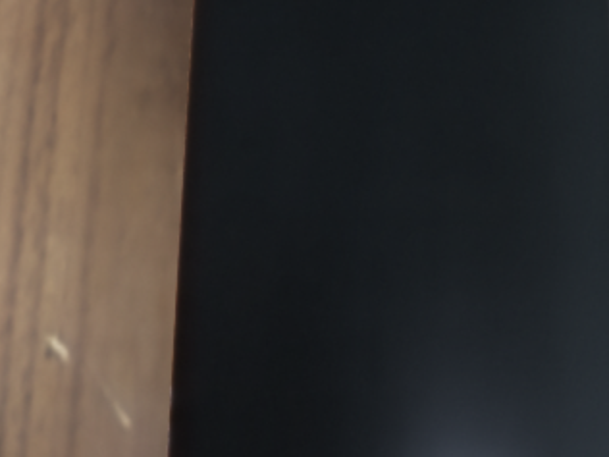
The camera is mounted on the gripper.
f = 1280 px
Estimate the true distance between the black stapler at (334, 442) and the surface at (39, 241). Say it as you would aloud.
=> One hundred eighty-one millimetres.
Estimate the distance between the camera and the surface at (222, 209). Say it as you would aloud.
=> Eighty-three millimetres.
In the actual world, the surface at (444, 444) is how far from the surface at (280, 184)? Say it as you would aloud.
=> Twenty millimetres.
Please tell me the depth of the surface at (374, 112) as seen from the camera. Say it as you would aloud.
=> Eighty-five millimetres.
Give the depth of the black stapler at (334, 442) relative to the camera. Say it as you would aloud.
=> Seventy-five millimetres.
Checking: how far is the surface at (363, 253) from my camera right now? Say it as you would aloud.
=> Eighty millimetres.
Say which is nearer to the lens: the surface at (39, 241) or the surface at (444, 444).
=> The surface at (444, 444).
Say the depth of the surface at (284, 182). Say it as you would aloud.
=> Eighty-three millimetres.
